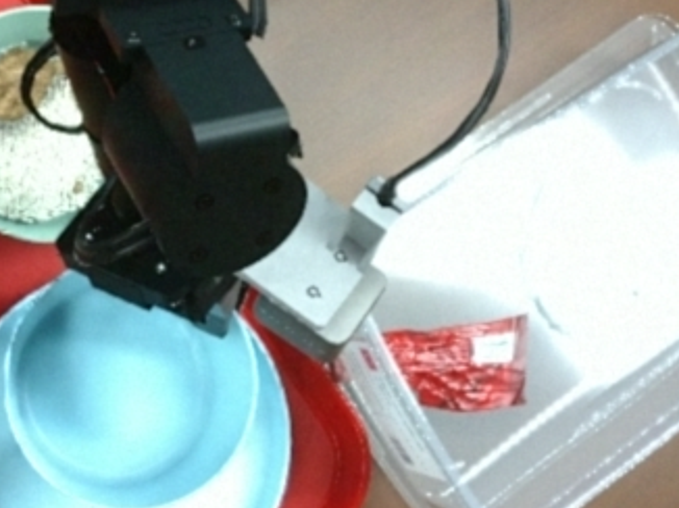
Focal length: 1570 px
### Which one is more in the foreground, the red snack wrapper located at (x=438, y=373) or the point at (x=121, y=159)?
the point at (x=121, y=159)

### Which one is more in the foreground, the point at (x=290, y=400) or the point at (x=78, y=402)?
the point at (x=78, y=402)

### Which one is more in the foreground, the point at (x=552, y=284) or the point at (x=359, y=257)?
the point at (x=359, y=257)

